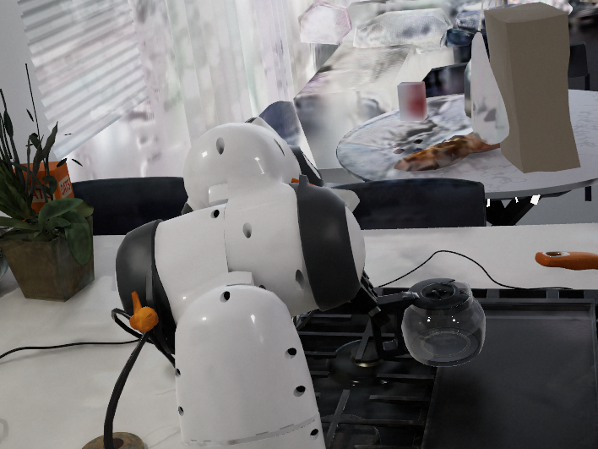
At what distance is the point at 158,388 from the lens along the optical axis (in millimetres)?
1504

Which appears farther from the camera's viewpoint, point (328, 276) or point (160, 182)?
point (160, 182)

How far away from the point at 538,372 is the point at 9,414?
83.8 centimetres

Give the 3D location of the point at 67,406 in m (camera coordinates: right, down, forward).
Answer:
(-0.379, 0.297, 1.488)

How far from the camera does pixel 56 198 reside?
6.588 feet

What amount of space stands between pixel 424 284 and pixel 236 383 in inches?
29.72

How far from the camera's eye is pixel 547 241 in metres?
1.839

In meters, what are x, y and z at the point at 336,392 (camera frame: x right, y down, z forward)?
(0.060, 0.267, 1.465)

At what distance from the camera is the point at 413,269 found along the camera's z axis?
179.9 centimetres

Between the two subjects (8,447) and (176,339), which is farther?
(8,447)

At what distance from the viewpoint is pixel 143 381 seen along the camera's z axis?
153.0cm

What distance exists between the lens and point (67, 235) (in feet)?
5.862

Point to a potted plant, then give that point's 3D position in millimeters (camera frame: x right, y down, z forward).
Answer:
(56,262), at (-483, 76, 1810)

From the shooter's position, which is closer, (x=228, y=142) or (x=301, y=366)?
(x=301, y=366)

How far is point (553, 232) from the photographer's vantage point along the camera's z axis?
1.872 m

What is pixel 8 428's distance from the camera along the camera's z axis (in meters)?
1.448

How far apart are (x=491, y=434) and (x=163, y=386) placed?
0.548 metres

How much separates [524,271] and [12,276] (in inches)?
43.21

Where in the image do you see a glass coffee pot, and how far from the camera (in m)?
[454,331], 1.320 m
